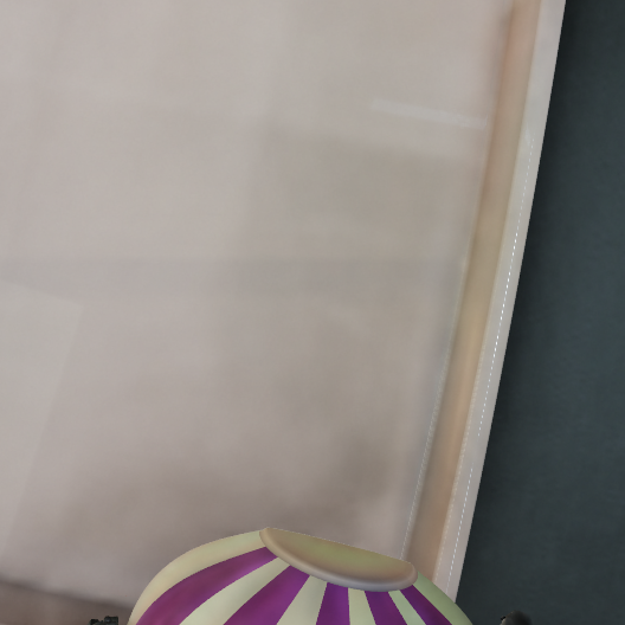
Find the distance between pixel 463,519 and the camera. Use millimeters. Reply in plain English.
Seen from the camera, pixel 463,519 lies at a depth of 154 mm.
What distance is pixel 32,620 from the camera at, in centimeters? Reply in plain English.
In this image, the depth of pixel 32,620 is roughly 15.8 cm.
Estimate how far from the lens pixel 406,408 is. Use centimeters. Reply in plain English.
In camera coordinates, pixel 406,408 has a depth of 16.4 cm.
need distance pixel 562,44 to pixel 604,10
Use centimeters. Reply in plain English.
In the real scene, pixel 562,44 and pixel 604,10 are separated by 1.2 cm, point to point.
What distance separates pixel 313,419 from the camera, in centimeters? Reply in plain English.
The range from the camera to pixel 313,419 is 16.4 cm.
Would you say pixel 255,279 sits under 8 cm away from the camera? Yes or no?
no
